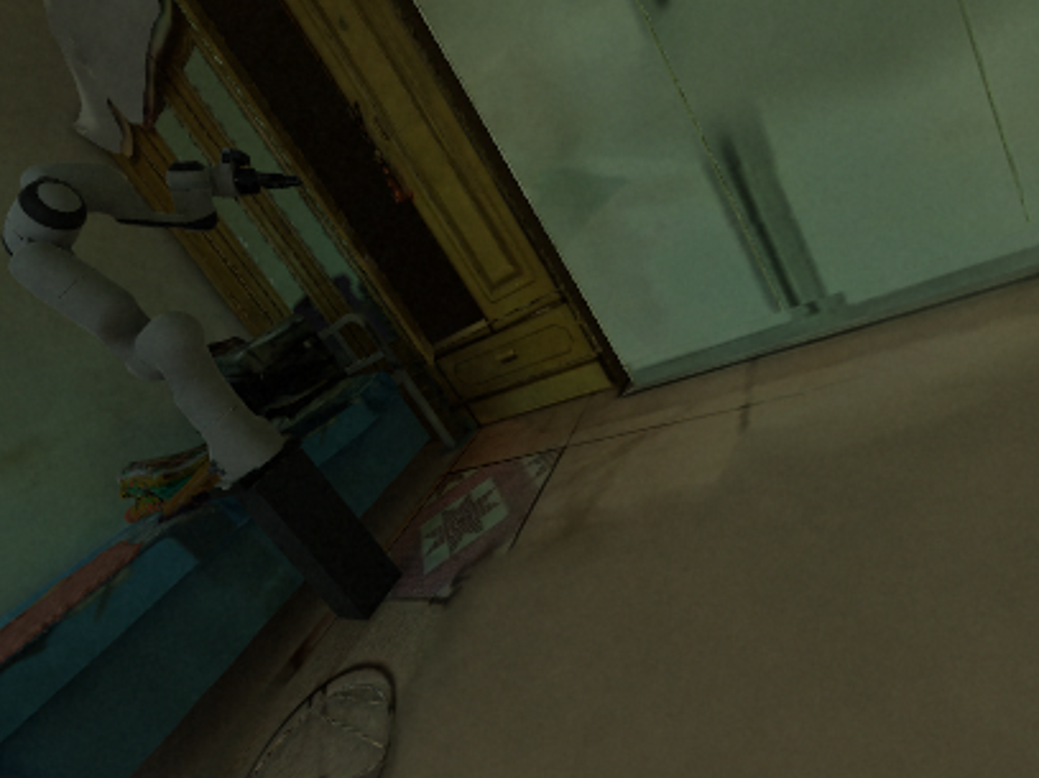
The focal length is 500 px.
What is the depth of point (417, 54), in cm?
130.7
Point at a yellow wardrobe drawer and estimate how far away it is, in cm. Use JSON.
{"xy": [504, 350], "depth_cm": 168.4}
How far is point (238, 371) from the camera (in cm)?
150.5
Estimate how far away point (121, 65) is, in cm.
173.1
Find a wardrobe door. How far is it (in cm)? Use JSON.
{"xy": [389, 103], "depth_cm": 140.7}
